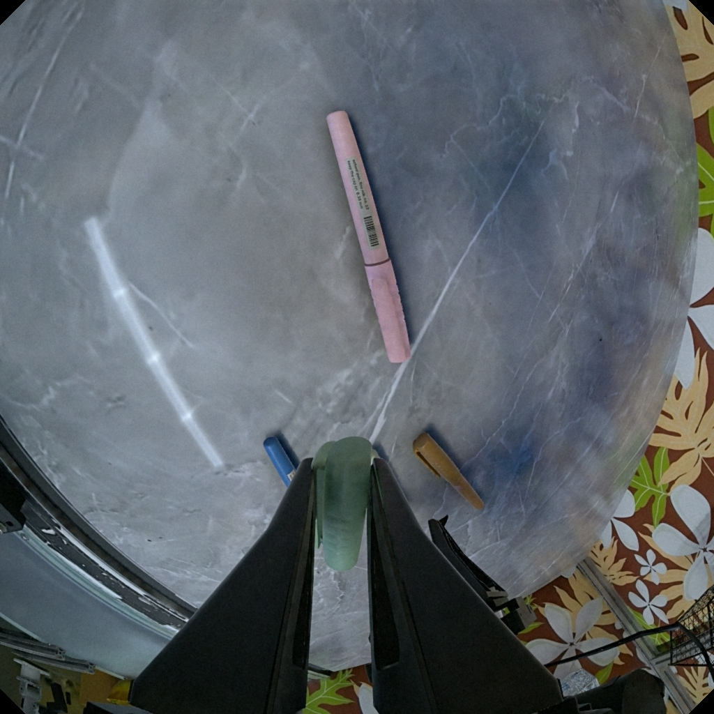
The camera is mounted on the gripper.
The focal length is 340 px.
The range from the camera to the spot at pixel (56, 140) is 94 millimetres.
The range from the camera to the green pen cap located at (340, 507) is 90 millimetres.
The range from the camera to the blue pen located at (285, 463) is 200 millimetres.
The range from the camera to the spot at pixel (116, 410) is 166 millimetres.
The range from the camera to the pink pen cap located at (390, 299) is 161 millimetres.
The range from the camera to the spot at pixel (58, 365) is 143 millimetres.
